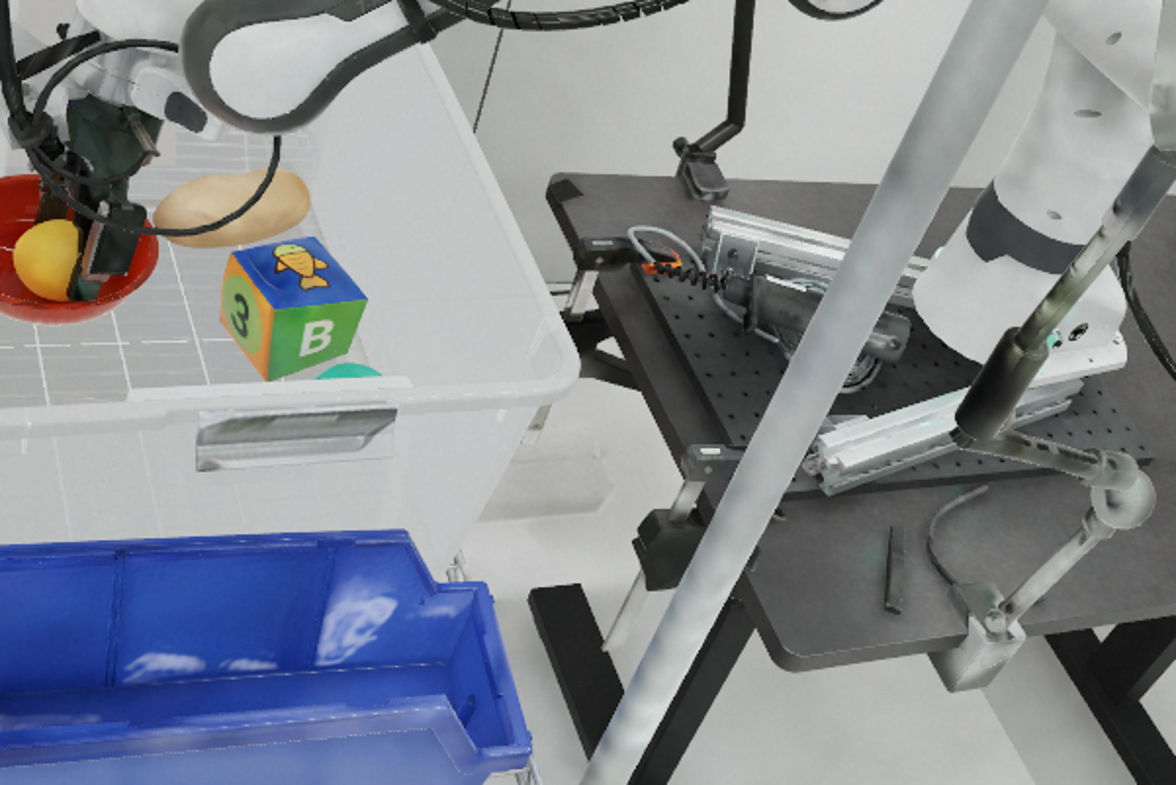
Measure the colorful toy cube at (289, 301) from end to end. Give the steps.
Physical span ~ 11.5 cm
Endpoints: (224, 326), (352, 279)
Span in the image = sqrt((352 - 224)**2 + (326 - 279)**2) = 136 px
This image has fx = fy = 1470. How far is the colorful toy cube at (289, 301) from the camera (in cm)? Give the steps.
Distance from the camera = focal length * physical span / span in the image = 1470 * 11.5 / 136 = 124.3 cm
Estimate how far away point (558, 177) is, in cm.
146.6
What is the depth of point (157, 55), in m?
1.03
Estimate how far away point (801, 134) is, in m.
2.50
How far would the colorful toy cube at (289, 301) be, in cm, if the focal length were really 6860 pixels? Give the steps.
Distance from the camera = focal length * physical span / span in the image = 6860 * 11.5 / 136 = 580.1 cm
